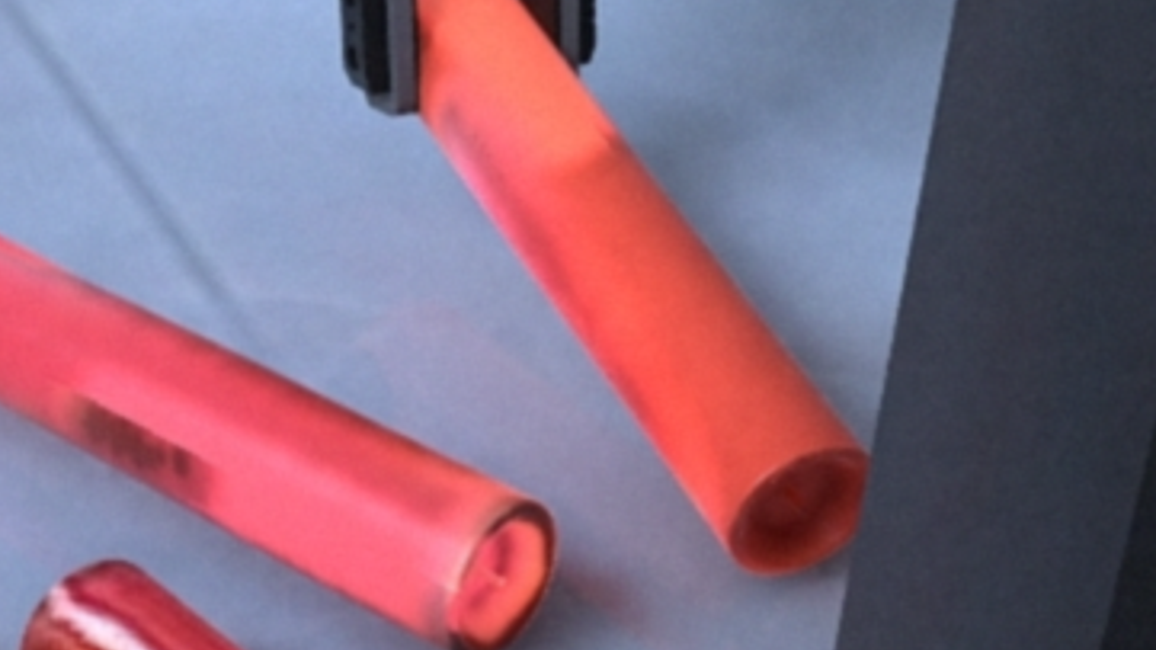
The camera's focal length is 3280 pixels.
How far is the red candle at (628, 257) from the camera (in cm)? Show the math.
Actual size: about 3.8 cm
Endpoints: (557, 313), (684, 215)
Size in the image = sqrt((684 - 557)^2 + (313 - 215)^2) = 160 px
Depth = focal length * actual size / size in the image = 3280 * 3.8 / 160 = 77.9 cm
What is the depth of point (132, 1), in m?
0.987
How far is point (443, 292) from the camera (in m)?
0.847
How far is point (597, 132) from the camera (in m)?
0.797
